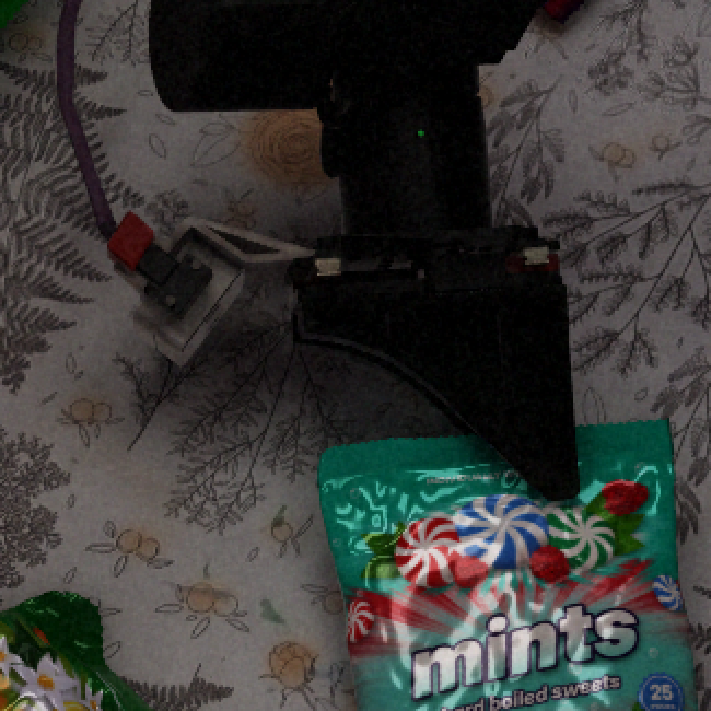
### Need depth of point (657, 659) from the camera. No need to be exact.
1.6 meters

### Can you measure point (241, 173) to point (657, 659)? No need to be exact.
0.3 meters

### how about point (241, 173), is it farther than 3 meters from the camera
Nope

